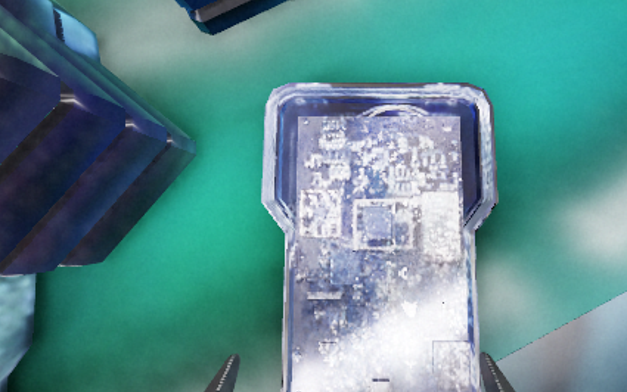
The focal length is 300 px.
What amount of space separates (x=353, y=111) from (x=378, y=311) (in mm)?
94

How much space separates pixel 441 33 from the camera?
0.154 m

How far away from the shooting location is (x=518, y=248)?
0.139 m

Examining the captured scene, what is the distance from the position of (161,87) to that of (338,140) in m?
0.108

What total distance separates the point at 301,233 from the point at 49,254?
0.099 metres

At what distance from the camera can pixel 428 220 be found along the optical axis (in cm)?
12.7

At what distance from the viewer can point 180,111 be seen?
176 millimetres

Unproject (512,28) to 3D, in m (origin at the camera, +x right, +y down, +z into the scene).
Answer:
(0.113, -0.094, 0.147)

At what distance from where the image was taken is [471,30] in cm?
15.1

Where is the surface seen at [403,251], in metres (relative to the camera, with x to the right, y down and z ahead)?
(0.042, 0.024, 0.130)

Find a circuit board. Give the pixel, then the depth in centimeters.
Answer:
[427, 174], 13.0 centimeters

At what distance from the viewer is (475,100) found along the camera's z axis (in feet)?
0.437

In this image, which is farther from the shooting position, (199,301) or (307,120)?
(199,301)

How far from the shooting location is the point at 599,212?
0.436 ft

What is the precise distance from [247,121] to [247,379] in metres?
0.131

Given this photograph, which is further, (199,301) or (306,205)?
(199,301)

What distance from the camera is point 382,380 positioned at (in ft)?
0.411

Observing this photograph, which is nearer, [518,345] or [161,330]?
[518,345]
